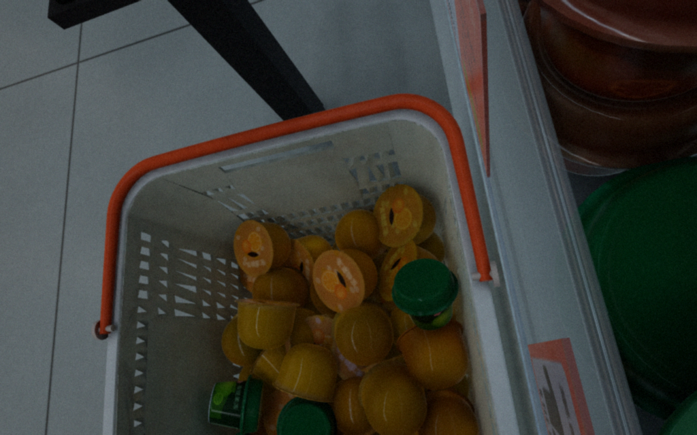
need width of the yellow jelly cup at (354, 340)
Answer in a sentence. I'd estimate 57 mm.
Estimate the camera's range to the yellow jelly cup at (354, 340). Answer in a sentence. It's 416 mm away.
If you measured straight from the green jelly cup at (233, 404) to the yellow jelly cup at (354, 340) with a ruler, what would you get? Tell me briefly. Just about 143 mm.
